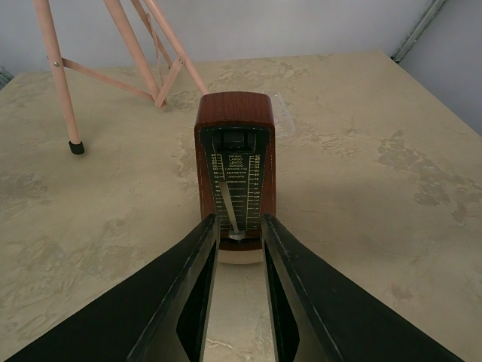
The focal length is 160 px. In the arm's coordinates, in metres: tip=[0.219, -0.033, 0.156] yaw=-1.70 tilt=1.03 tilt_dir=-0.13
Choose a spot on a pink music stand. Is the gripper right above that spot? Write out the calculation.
Pink music stand: pixel (111, 5)
Going straight down, the gripper lands at: (241, 243)
Gap right in the image ≈ -0.168 m
Gap up in the image ≈ 0.268 m
Image right, in the arm's axes = (cos(yaw), sin(yaw)) = (cos(-1.70), sin(-1.70)) = (-0.129, -0.992)
Image up, in the arm's axes = (-sin(yaw), cos(yaw)) = (0.992, -0.129)
Move = gap right × image right + gap up × image up = -0.168 × (-0.129, -0.992) + 0.268 × (0.992, -0.129) = (0.288, 0.132) m
Target = tip + move = (0.219, -0.033) + (0.288, 0.132) = (0.507, 0.099) m
Length of the move = √(0.288² + 0.132²) = 0.317 m
Lined up (within 0.02 m)? 0.317 ≥ 0.02, so no
